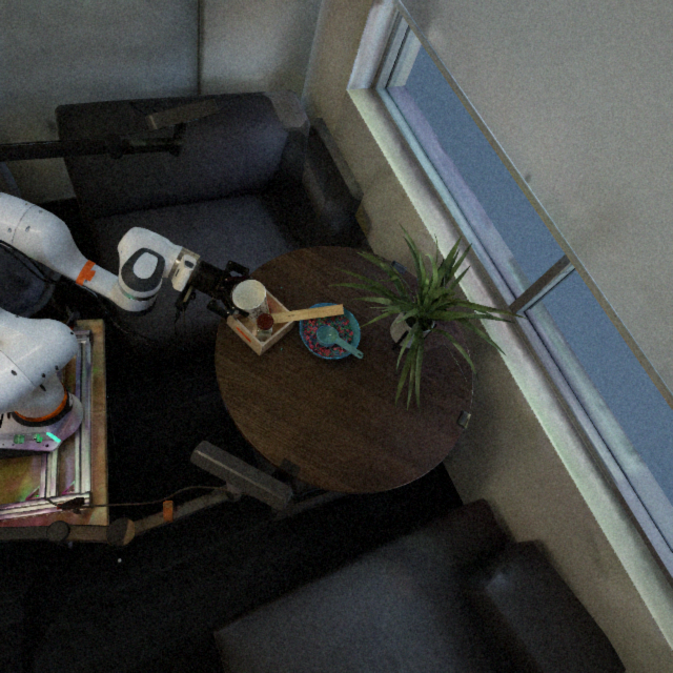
[request] what is distance of the paper cup at (x=248, y=293) to the camera
[m]
[reply] 1.34m.
[request] distance from camera to the potted green plant at (x=417, y=322) in m?
[reply] 1.36m.
[request] Give me the depth of the spot at pixel (x=314, y=317). [m]
[reply] 1.37m.
[request] am i right that the spot at pixel (x=470, y=283) is further from camera than the yellow wooden ruler at (x=321, y=312)
Answer yes or no.
[reply] Yes.
[request] Which is the closer of the two, the spot at pixel (x=185, y=486) or the teal measuring scoop at (x=329, y=337)?
[reply] The teal measuring scoop at (x=329, y=337).
[request] Is the spot at pixel (x=156, y=636) farther from the camera than the spot at pixel (x=203, y=339), or is it the other way around?
[reply] The spot at pixel (x=203, y=339).
[request] Now find how far the paper cup at (x=248, y=293) is from the teal measuring scoop at (x=329, y=337). [m]
[reply] 0.25m.
